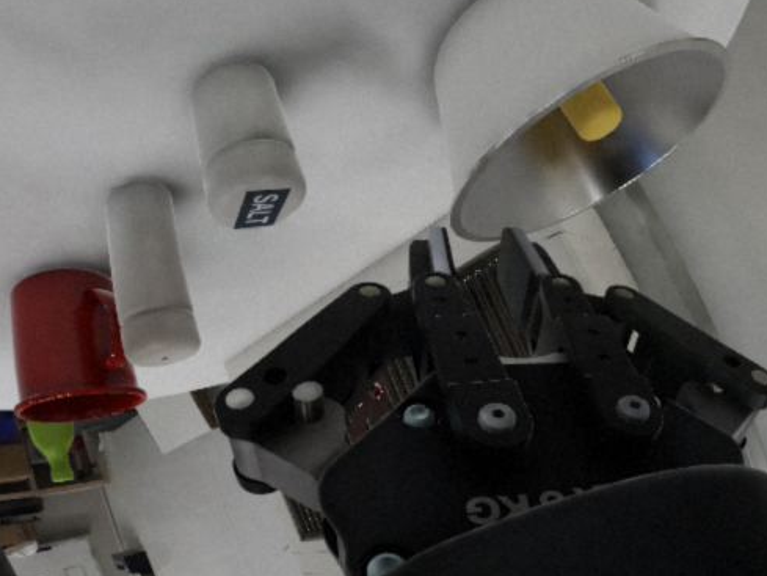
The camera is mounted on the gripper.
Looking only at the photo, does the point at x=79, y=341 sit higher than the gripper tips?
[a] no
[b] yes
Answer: [a]
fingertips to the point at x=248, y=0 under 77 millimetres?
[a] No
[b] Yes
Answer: [a]
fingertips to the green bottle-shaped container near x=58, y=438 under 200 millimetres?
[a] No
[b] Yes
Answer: [a]
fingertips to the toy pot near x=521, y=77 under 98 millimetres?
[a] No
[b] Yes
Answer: [b]
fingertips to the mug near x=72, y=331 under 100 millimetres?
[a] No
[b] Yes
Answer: [a]
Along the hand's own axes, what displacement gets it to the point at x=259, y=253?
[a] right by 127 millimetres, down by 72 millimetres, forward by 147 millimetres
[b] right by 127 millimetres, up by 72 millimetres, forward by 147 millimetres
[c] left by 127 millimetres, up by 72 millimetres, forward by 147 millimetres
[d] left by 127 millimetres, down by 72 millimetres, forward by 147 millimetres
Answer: [d]
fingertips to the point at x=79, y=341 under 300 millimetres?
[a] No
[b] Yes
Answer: [b]
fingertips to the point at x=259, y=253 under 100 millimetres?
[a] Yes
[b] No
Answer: [b]
